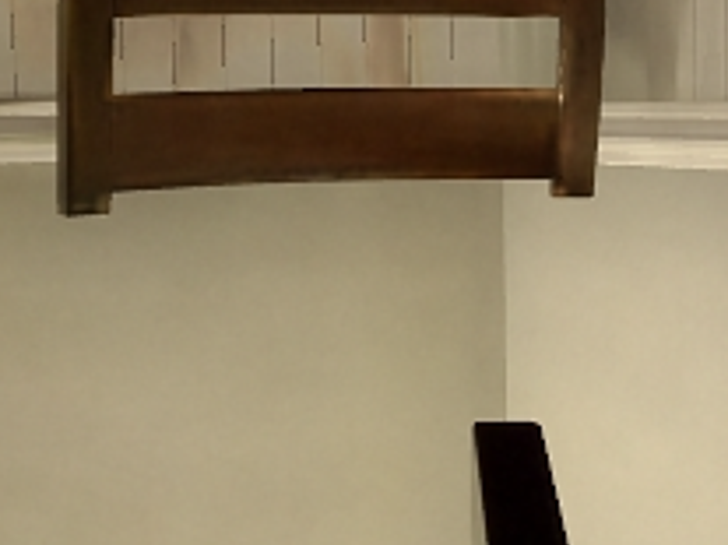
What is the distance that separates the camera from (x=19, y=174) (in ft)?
4.961

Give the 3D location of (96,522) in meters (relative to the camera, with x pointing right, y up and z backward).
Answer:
(-0.260, -0.244, -1.574)

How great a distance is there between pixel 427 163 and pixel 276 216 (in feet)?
1.189

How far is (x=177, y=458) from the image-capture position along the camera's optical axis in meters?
1.604

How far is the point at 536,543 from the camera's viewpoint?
5.34 inches

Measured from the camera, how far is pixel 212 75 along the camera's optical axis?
1581 mm

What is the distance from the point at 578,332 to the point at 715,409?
23.0 centimetres

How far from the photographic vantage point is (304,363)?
5.426ft

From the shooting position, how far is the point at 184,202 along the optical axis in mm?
1583

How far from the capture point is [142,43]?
5.078 ft

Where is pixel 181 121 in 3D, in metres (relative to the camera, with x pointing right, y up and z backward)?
(-0.137, 0.113, -1.220)

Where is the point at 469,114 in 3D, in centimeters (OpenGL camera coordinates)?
(8.4, 12.6, -128.0)

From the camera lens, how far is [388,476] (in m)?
1.708

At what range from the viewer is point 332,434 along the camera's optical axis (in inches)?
65.94
